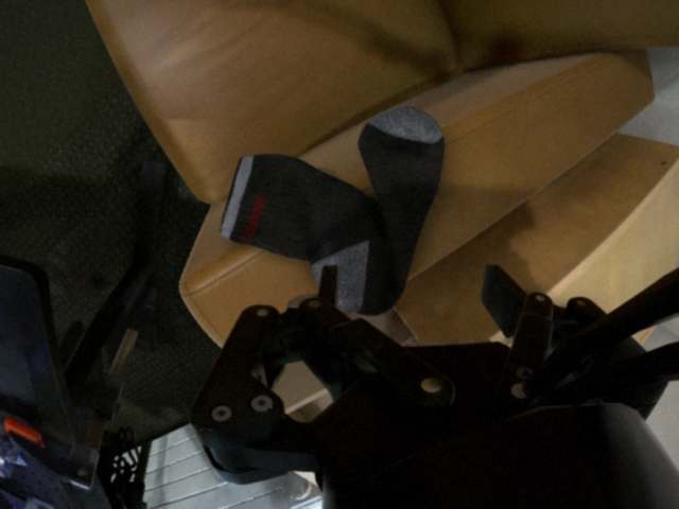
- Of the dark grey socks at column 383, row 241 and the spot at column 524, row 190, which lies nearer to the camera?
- The dark grey socks at column 383, row 241 is nearer the lens.
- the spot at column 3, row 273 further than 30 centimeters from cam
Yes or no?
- no
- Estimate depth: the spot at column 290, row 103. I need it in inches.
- Roughly 16.1 inches from the viewpoint.
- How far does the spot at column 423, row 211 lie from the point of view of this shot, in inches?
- Maybe 9.3 inches.
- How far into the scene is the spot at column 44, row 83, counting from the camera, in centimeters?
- Close to 59.2 centimeters.
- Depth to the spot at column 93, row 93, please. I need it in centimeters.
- The spot at column 93, row 93 sits about 66.4 centimeters away.
